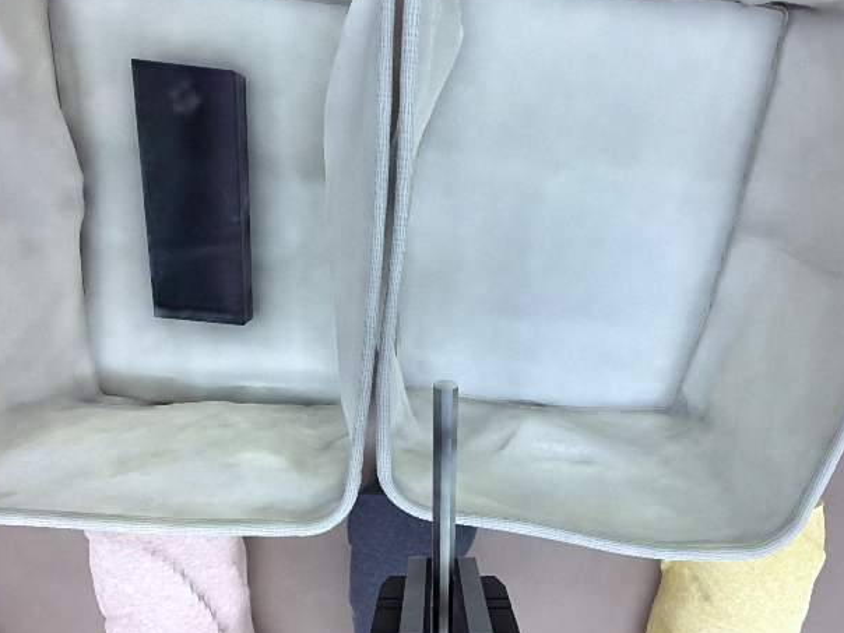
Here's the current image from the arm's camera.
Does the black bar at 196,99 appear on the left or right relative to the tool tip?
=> left
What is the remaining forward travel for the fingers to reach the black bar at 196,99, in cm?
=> around 16.9 centimetres
